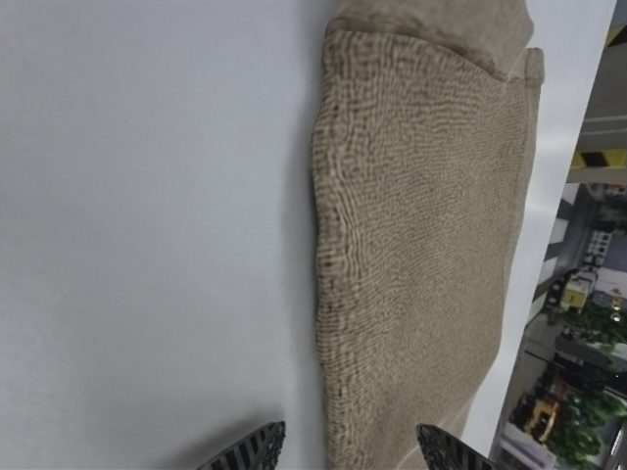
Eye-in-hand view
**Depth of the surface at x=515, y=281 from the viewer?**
25 centimetres

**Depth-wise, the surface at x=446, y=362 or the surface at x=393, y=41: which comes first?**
The surface at x=393, y=41

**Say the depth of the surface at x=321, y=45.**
7 centimetres

